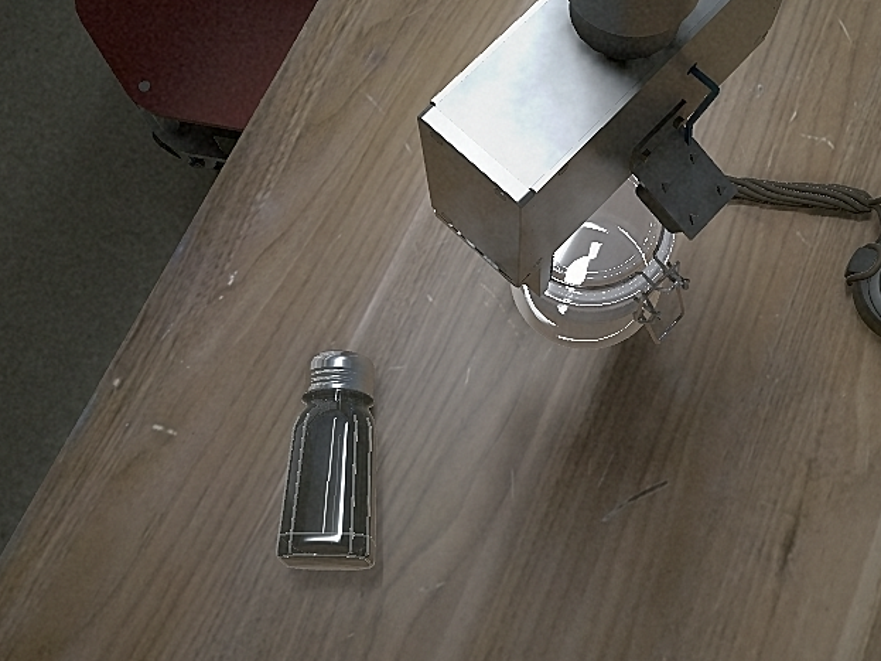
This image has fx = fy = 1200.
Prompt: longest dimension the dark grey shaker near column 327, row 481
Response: 8.6 cm

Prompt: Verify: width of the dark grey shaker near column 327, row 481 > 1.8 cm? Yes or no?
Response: yes

